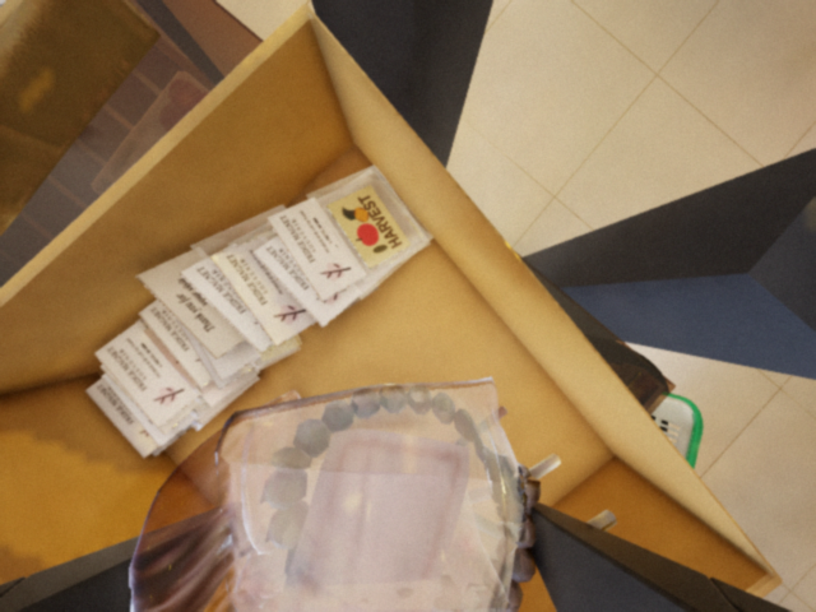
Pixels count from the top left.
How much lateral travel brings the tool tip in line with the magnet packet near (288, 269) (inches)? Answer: About 2.6 inches left.
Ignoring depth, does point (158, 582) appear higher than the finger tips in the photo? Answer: No.
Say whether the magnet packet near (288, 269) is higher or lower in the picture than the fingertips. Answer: In the picture, the magnet packet near (288, 269) appears higher than the fingertips.
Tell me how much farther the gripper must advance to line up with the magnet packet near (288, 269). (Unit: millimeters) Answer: About 76 millimeters.
